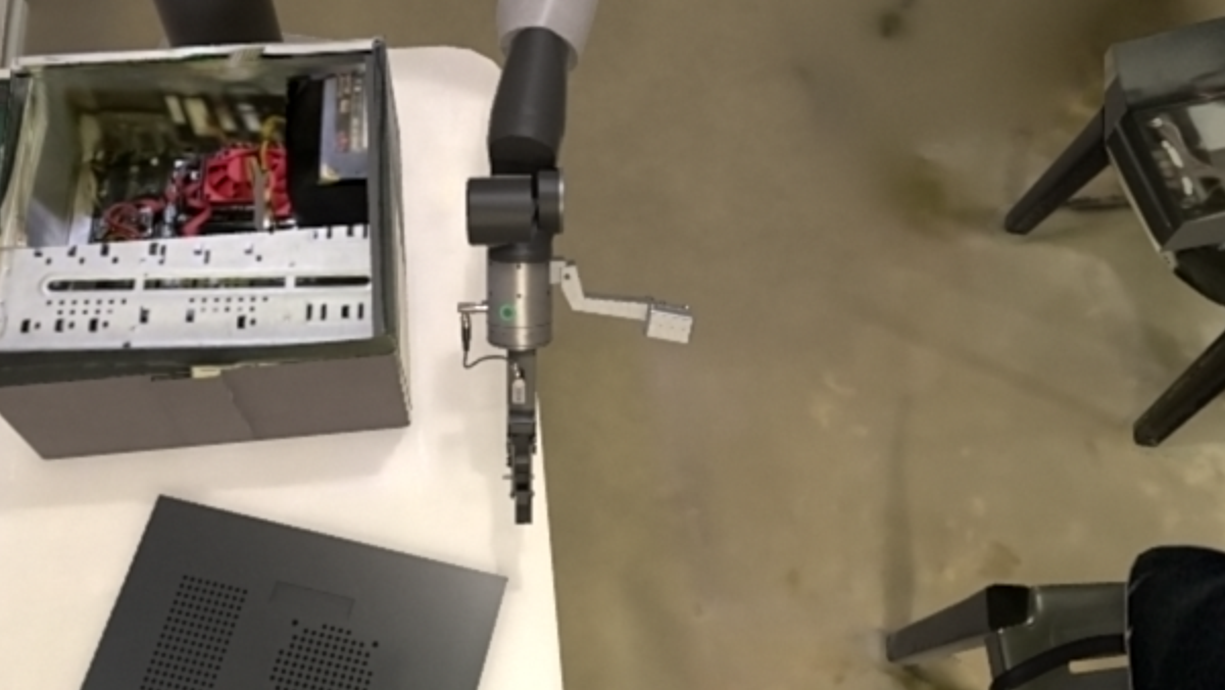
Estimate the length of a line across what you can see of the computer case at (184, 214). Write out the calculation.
True size: about 37.3 cm
Opposite edges: (175, 49), (197, 446)
Size in pixels = sqrt((197 - 175)^2 + (446 - 49)^2) = 398 px
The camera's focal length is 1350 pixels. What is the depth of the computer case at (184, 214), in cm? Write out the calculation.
Depth = focal length * true size / size in pixels = 1350 * 37.3 / 398 = 126.5 cm
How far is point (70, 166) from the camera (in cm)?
140.4
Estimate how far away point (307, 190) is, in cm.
125.6
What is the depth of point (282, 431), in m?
1.272
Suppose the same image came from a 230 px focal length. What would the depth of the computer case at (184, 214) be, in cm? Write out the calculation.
Depth = focal length * true size / size in pixels = 230 * 37.3 / 398 = 21.6 cm
